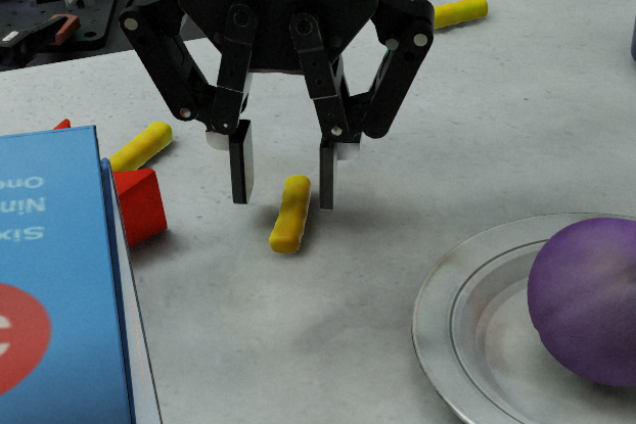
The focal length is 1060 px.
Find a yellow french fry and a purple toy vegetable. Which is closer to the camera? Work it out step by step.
Yellow french fry: pixel (455, 16), depth: about 68.3 cm
Purple toy vegetable: pixel (626, 334), depth: about 37.6 cm
Depths: 37.6 < 68.3
Closer to the camera: purple toy vegetable
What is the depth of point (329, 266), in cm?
48.5
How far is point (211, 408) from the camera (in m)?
0.413
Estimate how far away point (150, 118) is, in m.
0.598
